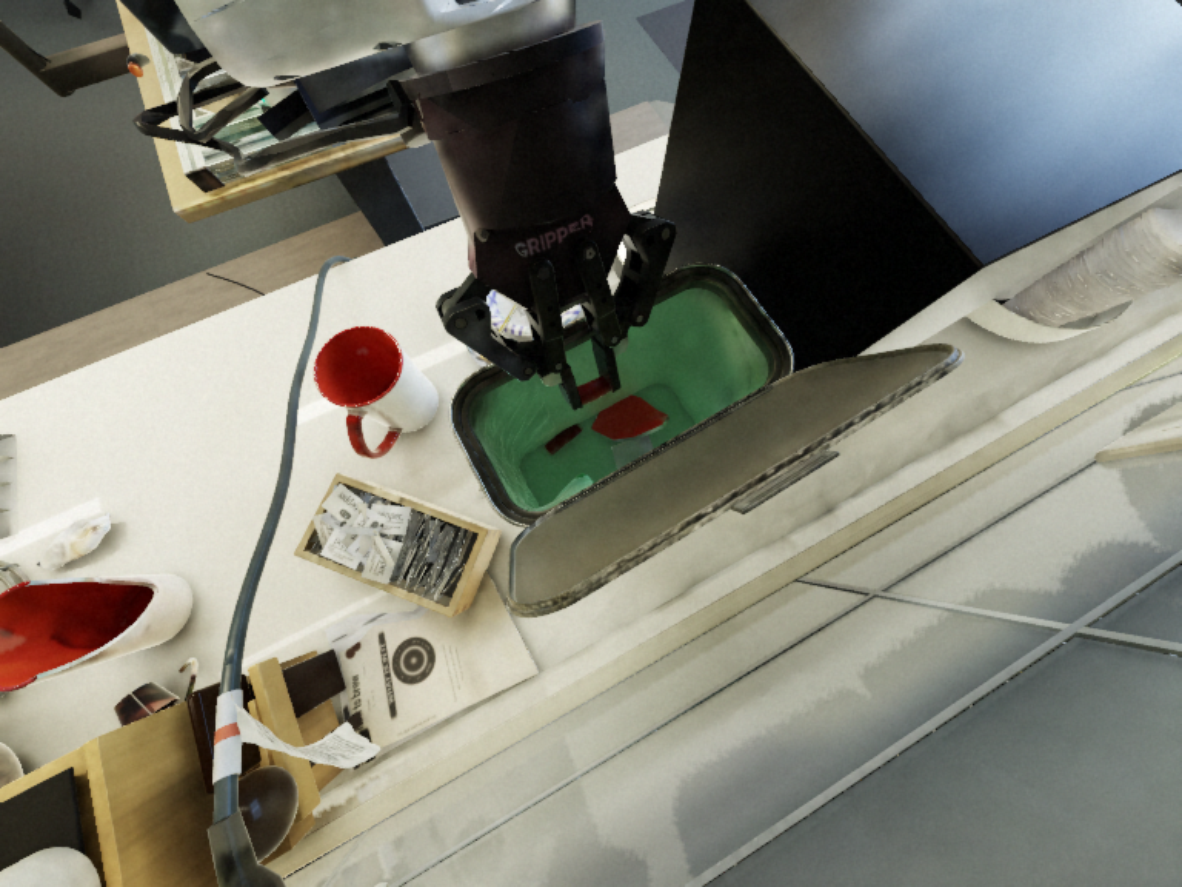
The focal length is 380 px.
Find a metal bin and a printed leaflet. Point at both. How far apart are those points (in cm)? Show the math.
Metal bin: pixel (607, 530), depth ≈ 17.6 cm
Printed leaflet: pixel (451, 658), depth ≈ 40.9 cm
Gap in the image plane ≈ 24.9 cm
Depth gap = 40.9 − 17.6 = 23.3 cm
Distance = √(gap in the image plane² + depth gap²) = √(24.9² + 23.3²) = 34.1 cm
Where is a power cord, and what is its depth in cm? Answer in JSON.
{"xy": [225, 806], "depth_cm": 18.0}
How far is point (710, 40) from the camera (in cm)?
22.7
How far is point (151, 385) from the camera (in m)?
0.495
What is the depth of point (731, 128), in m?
0.241
